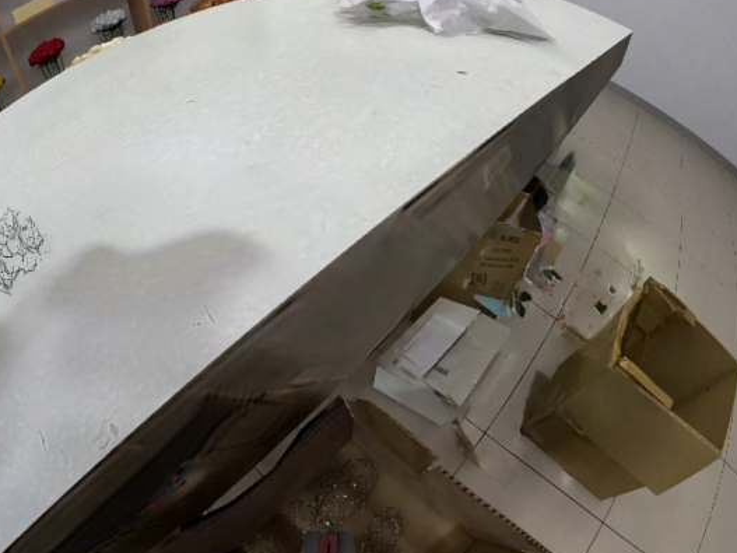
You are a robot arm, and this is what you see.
From the hand's current position, pixel (544, 95) is to the right.
Depth-wise, along the approach, pixel (544, 95) lies in front of the fingers by 19 centimeters.
The distance separating pixel (58, 468) from the fingertips is 12 centimeters.
To line up on pixel (244, 133), the camera view shows the gripper should go up.
Taken left-right from the claw, pixel (244, 133) is located 7 centimeters left.
The distance from the camera to pixel (244, 133) is 25 centimeters.
